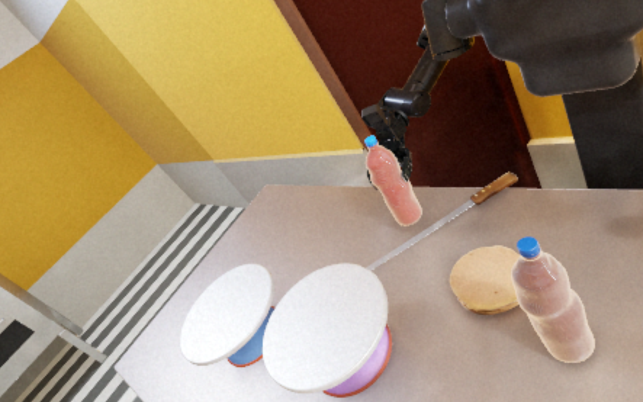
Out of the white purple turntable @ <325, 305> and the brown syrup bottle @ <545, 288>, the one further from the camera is the white purple turntable.
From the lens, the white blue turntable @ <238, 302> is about 111.4 cm away.
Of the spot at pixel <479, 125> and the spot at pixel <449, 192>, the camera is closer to the spot at pixel <449, 192>.
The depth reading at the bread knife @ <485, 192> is 109.5 cm.
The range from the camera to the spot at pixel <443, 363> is 84.0 cm.
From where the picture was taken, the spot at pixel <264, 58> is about 213.4 cm away.
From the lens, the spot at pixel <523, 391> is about 73.0 cm away.
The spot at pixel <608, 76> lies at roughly 78.2 cm from the camera.
